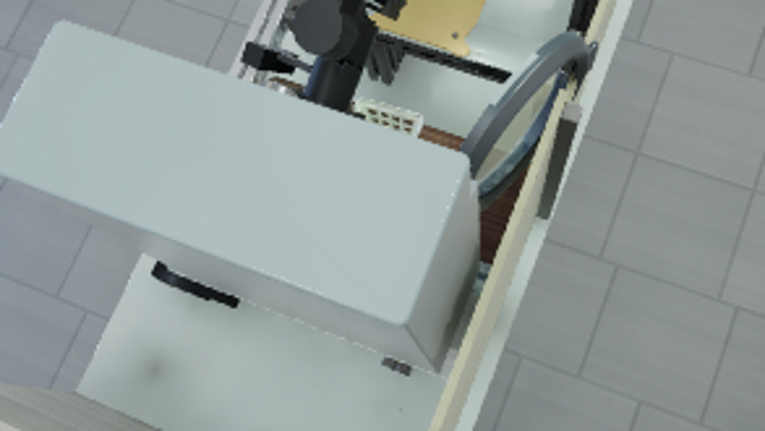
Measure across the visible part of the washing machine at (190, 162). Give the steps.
Real size ≈ 46.4 cm
Endpoints: (15, 94), (477, 274)
Apparent size = √((477 - 15)² + (274 - 94)²) = 496 px
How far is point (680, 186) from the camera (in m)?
1.919
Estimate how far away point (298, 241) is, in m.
0.563
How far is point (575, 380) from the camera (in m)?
1.833
